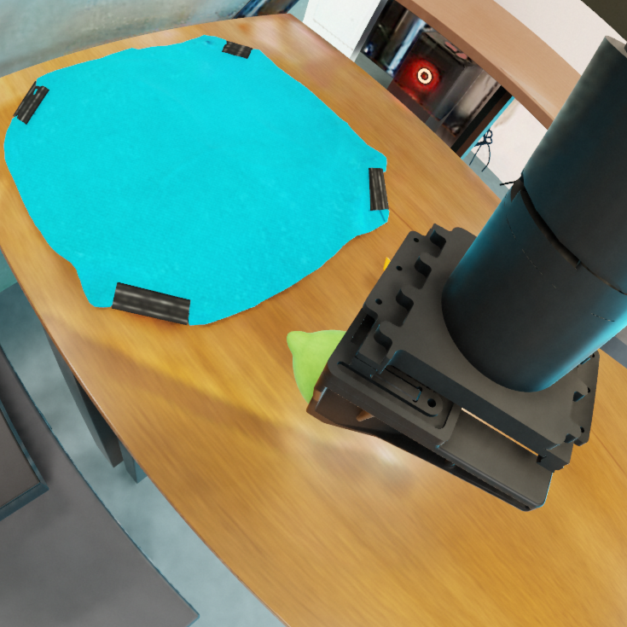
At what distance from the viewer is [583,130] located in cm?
8.8

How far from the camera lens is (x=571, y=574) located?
298 mm

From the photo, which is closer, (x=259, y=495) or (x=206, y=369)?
(x=259, y=495)

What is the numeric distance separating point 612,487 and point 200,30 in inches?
26.44

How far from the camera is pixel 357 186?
15.95 inches

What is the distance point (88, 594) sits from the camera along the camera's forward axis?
0.832ft

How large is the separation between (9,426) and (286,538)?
0.20 m

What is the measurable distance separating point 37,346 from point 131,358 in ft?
2.79

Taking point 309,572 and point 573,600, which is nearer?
point 309,572

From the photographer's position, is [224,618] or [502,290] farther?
[224,618]

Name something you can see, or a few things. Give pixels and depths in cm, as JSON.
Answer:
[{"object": "blue cloth", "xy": [235, 138], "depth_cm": 37.9}]

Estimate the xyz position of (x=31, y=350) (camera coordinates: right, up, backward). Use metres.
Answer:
(-0.659, -0.080, -0.914)

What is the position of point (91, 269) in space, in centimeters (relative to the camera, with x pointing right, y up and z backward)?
(-14.7, 3.0, -27.5)

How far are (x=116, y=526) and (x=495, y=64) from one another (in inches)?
36.82

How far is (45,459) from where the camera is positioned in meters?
0.29

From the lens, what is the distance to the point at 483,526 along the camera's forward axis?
0.960 ft

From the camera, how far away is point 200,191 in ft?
1.11

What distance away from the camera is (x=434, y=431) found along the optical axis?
0.481 feet
